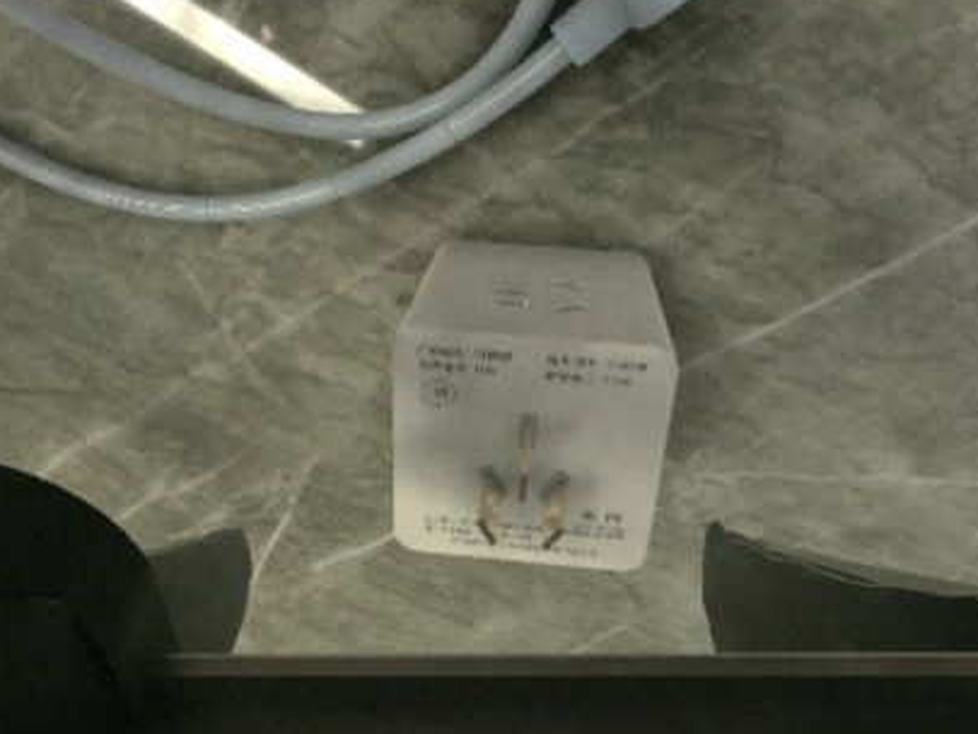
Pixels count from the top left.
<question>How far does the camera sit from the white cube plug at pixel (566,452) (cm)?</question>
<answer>about 16.6 centimetres</answer>
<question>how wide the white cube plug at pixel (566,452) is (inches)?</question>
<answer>about 2.3 inches</answer>
